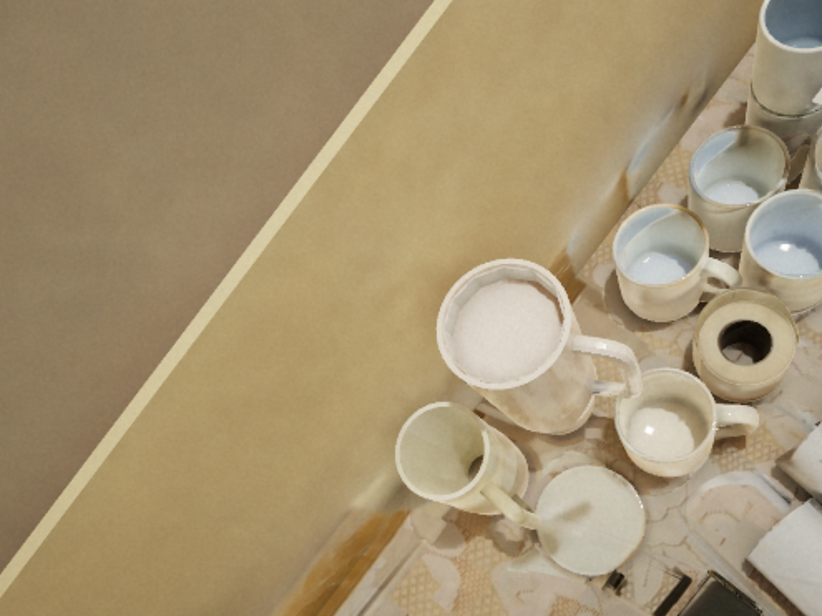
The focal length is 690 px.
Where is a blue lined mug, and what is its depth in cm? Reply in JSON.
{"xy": [670, 256], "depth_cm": 69.7}
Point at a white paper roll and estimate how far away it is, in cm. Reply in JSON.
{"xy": [799, 543], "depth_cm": 55.1}
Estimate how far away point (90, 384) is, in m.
0.352
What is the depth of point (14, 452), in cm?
34.1
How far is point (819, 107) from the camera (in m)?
0.598
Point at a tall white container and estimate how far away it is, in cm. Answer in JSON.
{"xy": [490, 319], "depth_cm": 51.6}
